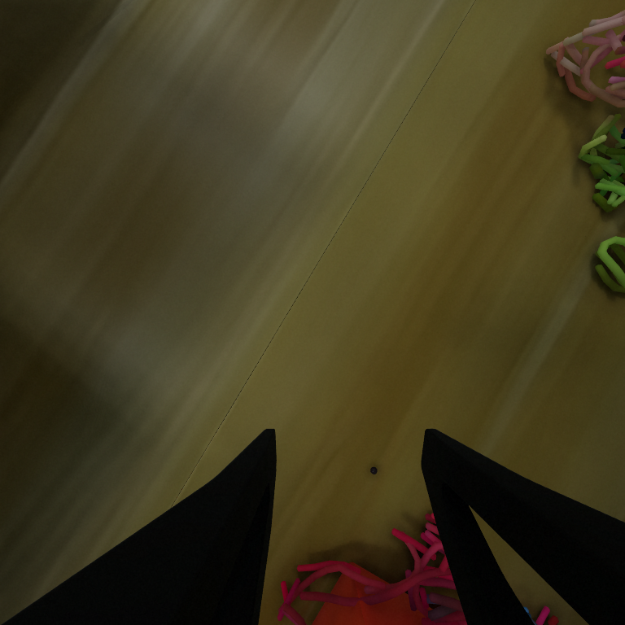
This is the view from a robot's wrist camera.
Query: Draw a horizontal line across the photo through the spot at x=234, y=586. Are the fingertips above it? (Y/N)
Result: Y
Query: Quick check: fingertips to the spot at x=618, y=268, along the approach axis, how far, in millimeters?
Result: ~174 millimeters
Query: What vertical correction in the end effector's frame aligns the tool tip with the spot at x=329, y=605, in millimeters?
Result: 221 millimeters down
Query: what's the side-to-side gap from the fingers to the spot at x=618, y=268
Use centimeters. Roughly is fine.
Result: 23 centimeters to the right
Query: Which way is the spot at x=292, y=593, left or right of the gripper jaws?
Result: left
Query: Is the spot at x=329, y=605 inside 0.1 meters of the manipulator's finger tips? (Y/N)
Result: N
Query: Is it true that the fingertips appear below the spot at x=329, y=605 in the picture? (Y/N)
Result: N
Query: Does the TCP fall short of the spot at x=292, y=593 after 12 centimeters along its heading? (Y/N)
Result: N
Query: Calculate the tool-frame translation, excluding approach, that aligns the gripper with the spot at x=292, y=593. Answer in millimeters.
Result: 26 millimeters to the left; 198 millimeters down
